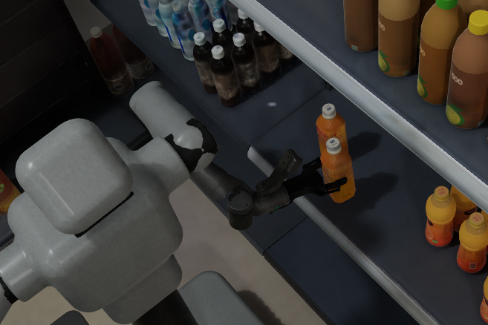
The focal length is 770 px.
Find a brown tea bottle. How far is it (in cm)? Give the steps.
Pixel: (395, 44)
Edge pixels: (378, 38), (417, 38)
Size in the image = 417 − 378 = 39 px
Physical size ≈ 5.9 cm
Depth = focal length × physical size ÷ size in the image = 770 × 5.9 ÷ 39 = 116.5 cm
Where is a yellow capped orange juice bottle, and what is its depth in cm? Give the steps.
Pixel: (435, 223)
Edge pixels: (427, 219), (453, 220)
Size in the image = √((453 − 427)² + (220 − 219)²) = 26 px
Physical size ≈ 5.6 cm
Depth = focal length × physical size ÷ size in the image = 770 × 5.6 ÷ 26 = 165.8 cm
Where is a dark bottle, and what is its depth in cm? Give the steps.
Pixel: (226, 86)
Edge pixels: (214, 79), (236, 73)
Size in the image = √((236 − 214)² + (79 − 73)²) = 23 px
Physical size ≈ 6.4 cm
Depth = focal length × physical size ÷ size in the image = 770 × 6.4 ÷ 23 = 214.3 cm
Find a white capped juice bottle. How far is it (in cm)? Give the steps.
Pixel: (338, 167)
Edge pixels: (323, 177), (352, 171)
Size in the image = √((352 − 323)² + (177 − 171)²) = 30 px
Physical size ≈ 7.4 cm
Depth = focal length × physical size ÷ size in the image = 770 × 7.4 ÷ 30 = 189.9 cm
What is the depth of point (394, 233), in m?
1.876
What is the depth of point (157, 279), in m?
1.544
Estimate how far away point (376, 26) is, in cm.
127.0
